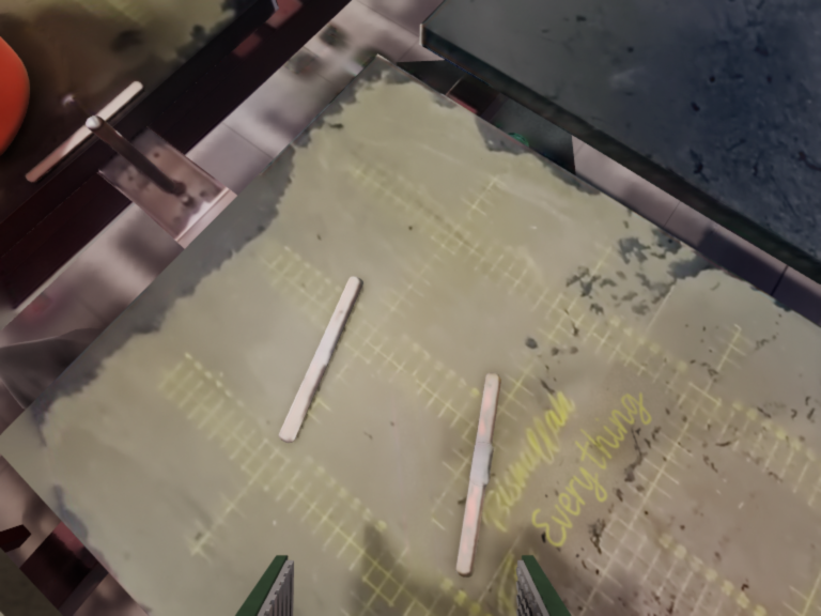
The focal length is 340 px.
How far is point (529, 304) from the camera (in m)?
0.253
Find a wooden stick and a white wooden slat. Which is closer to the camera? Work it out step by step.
Wooden stick: at (463, 568), depth ≈ 21.0 cm
White wooden slat: at (342, 306), depth ≈ 25.1 cm
Comparison: 21.0 < 25.1
Closer to the camera: wooden stick
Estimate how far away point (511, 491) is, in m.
0.223
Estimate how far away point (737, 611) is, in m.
0.206
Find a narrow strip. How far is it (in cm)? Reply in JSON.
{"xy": [44, 164], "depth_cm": 28.2}
